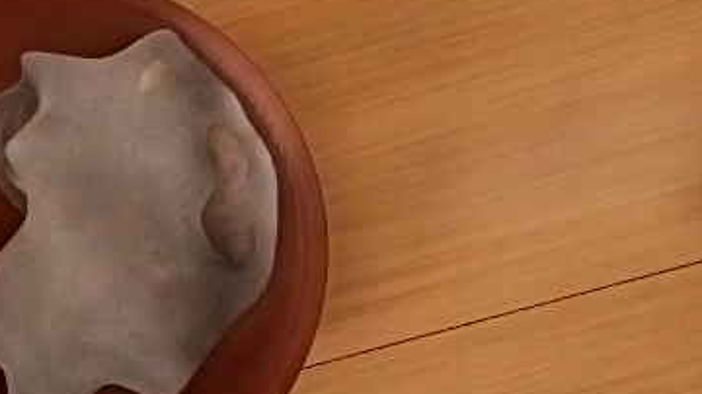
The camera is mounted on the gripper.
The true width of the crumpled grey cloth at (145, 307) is 2.7in.
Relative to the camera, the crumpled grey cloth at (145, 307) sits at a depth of 5.5in.
